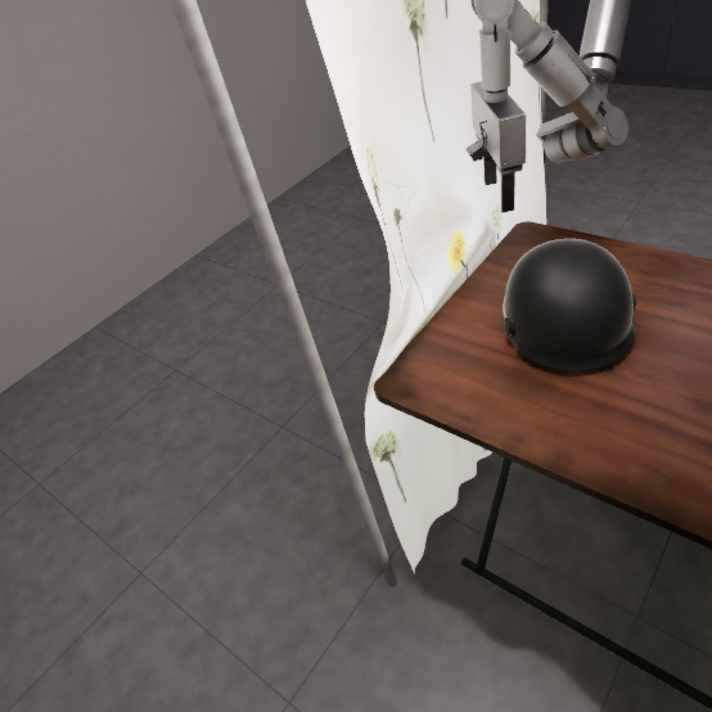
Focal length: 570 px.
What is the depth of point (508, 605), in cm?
142.2
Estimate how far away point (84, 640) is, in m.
1.525
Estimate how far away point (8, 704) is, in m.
1.434
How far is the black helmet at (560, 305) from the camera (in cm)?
94.7
